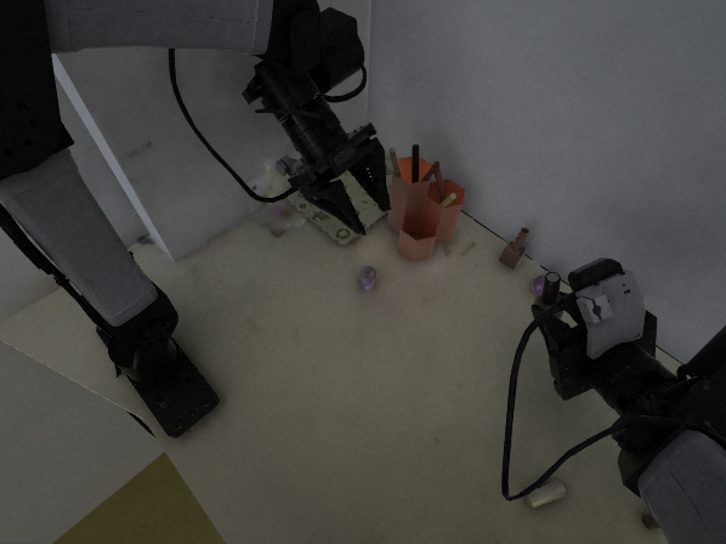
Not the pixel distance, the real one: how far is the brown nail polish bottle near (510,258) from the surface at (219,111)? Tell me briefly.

Estimated: 463 mm.

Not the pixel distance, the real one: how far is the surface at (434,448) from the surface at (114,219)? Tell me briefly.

Estimated: 548 mm.

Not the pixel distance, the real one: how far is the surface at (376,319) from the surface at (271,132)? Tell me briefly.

Estimated: 318 mm.

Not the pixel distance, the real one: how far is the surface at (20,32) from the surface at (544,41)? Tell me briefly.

Estimated: 478 mm.

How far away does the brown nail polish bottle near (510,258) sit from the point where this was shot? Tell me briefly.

660 mm or so.

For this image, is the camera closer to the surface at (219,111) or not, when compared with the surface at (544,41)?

No.

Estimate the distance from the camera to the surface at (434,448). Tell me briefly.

About 525 mm.

